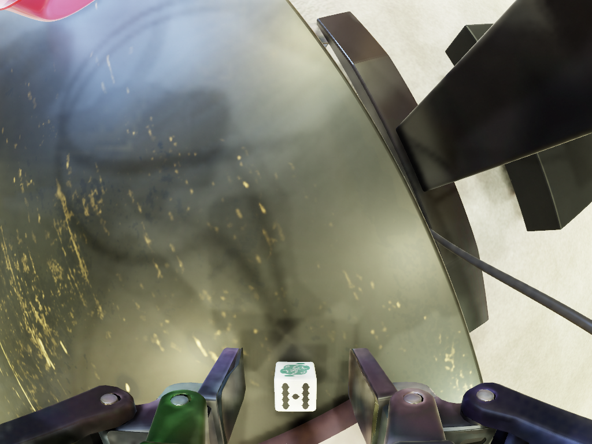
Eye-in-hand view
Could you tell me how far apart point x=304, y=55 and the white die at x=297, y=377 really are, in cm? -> 13.7 cm
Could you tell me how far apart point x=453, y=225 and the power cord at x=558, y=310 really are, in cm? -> 27.5 cm
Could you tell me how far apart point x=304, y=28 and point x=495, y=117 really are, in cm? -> 17.8 cm
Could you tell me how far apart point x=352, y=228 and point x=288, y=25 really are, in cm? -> 10.3 cm
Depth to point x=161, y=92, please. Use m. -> 0.114 m
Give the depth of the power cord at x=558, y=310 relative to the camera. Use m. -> 0.112 m
